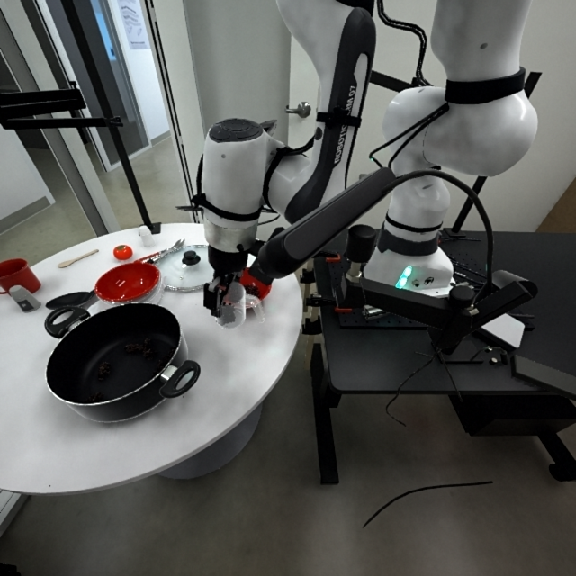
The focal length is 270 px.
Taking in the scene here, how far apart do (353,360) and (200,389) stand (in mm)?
339

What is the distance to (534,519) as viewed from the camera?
0.989m

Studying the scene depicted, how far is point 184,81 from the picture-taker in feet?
5.271

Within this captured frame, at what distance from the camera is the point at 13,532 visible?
3.018 ft

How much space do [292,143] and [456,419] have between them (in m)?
1.824

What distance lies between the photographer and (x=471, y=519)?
3.226ft

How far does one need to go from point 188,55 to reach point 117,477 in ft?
6.512

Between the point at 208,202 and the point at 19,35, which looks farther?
the point at 19,35

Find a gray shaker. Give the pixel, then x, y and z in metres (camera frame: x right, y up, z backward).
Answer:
(22,300), at (-0.706, -0.032, -0.711)

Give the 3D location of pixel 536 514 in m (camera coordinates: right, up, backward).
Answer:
(0.934, -0.849, -1.001)

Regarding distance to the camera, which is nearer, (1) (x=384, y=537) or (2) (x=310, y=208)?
(2) (x=310, y=208)

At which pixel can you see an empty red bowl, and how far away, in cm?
[139, 281], 80.8 cm

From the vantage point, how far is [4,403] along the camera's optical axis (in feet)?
1.810

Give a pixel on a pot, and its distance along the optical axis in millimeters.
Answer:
(130, 386), 584 millimeters

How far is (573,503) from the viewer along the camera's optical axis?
102.9 centimetres

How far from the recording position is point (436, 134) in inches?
16.96

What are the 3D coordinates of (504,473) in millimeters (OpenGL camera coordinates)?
(888, -762, -1094)

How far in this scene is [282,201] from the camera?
398 millimetres

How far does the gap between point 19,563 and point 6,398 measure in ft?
2.569

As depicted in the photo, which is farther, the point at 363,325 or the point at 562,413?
the point at 562,413

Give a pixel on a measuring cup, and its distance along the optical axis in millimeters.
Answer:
(229, 318), 572 millimeters
